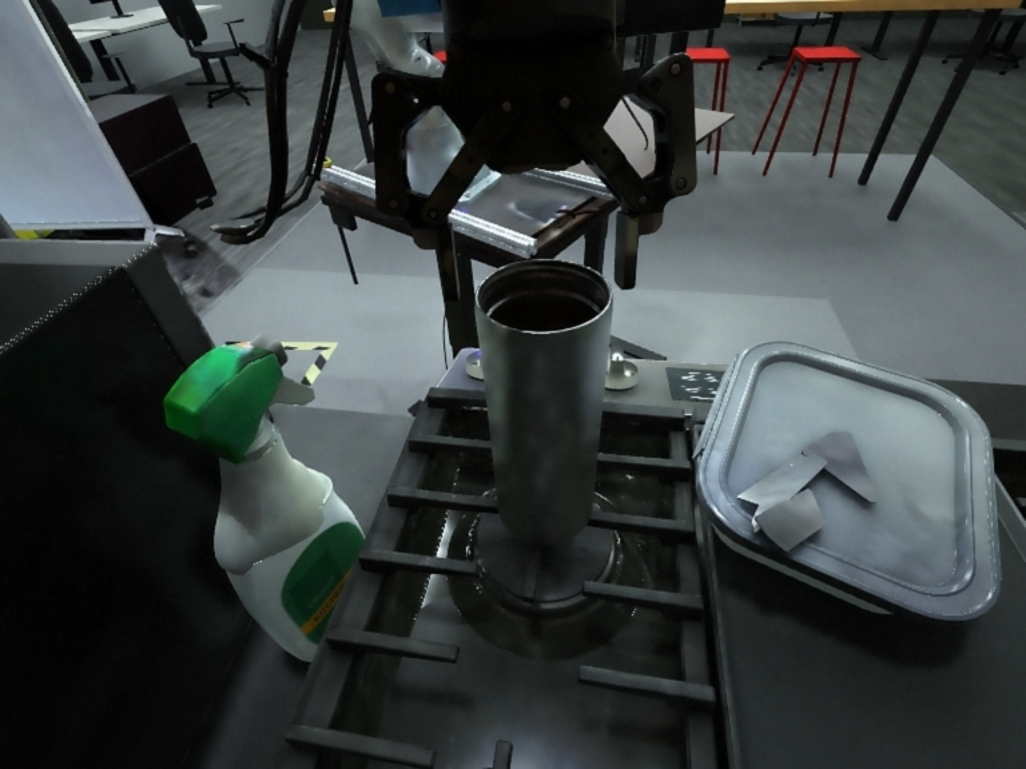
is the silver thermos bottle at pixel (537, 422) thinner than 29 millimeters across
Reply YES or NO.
NO

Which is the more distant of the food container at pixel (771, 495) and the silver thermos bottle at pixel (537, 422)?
The food container sits farther back.

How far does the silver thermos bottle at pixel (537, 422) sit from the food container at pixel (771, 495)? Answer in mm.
Around 170 millimeters.

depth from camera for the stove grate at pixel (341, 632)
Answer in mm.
Its depth is about 339 millimeters.

